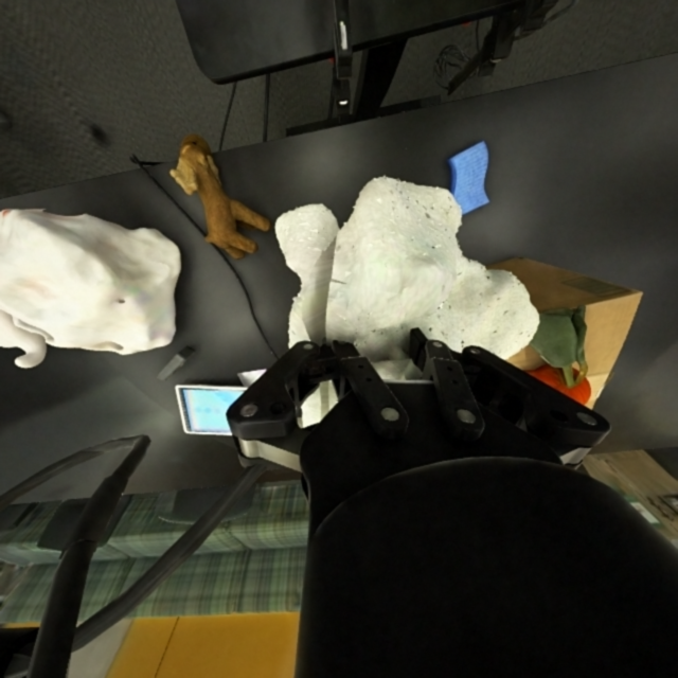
Estimate, in the real 3D scene, the distance from pixel (539, 457) to the eraser near (174, 362). Write numbers in words.
Answer:
Eighty centimetres
What's the z-distance of the brown plush animal near (199, 165) from the camera? Write numbers in words.
Answer:
Forty centimetres
I want to know how far pixel (404, 594) is from the camera. Write numbers in words.
Answer:
Three centimetres
how far the brown plush animal near (199, 165) from the blue sponge near (470, 195)
Write numbers in words.
Answer:
Fifty-three centimetres
is the eraser near (174, 362) behind pixel (525, 446) depth-wise
(Y/N)
Answer:
Y
Which object lies further away from the lens, pixel (433, 415) or the blue sponge near (470, 195)?
Answer:
The blue sponge near (470, 195)
